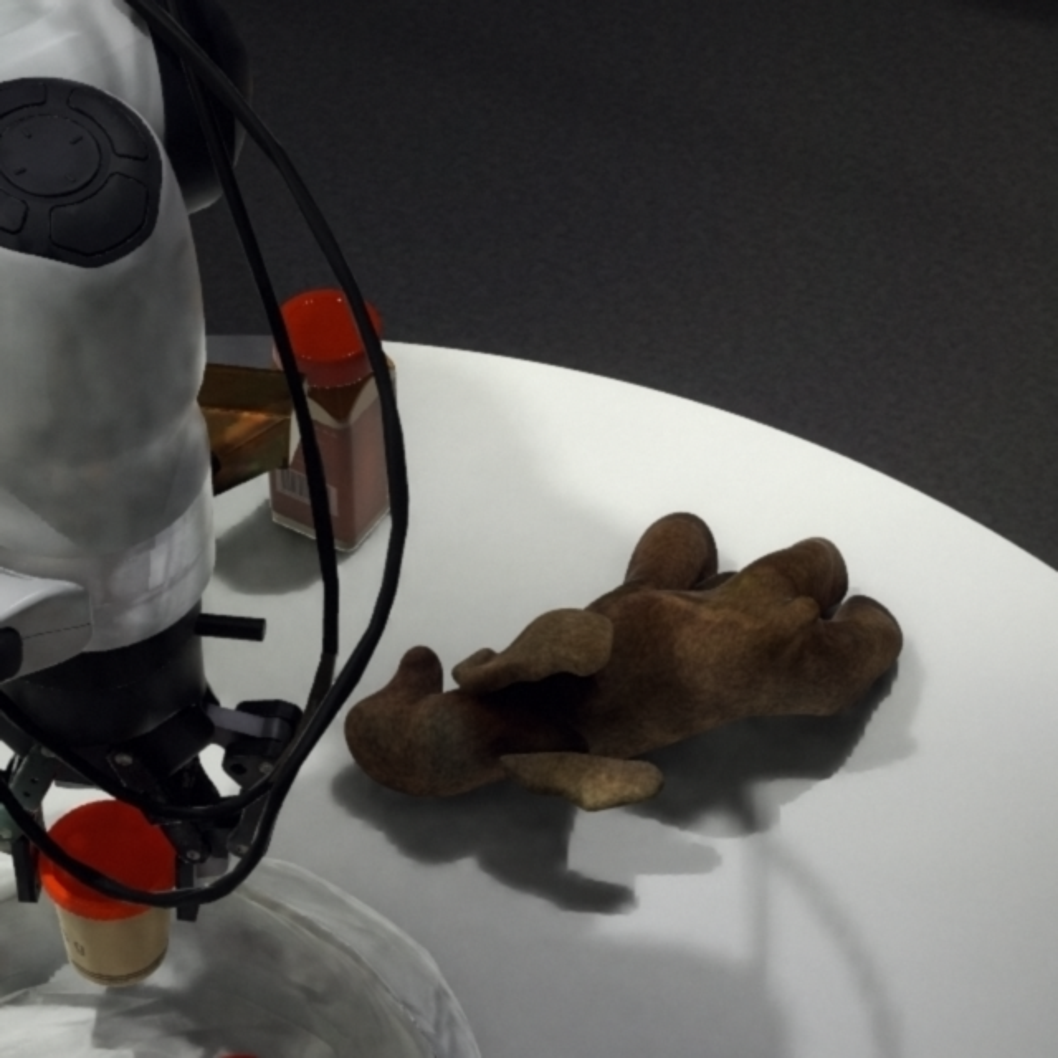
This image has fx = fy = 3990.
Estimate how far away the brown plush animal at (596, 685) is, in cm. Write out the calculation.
Real span: about 20.9 cm
Opposite edges: (380, 784), (847, 571)
Span in the image = sqrt((847 - 380)^2 + (784 - 571)^2) = 513 px
Depth = focal length * real span / span in the image = 3990 * 20.9 / 513 = 162.6 cm
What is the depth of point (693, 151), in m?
2.960
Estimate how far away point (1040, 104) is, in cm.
300.0
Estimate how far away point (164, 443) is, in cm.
123.8
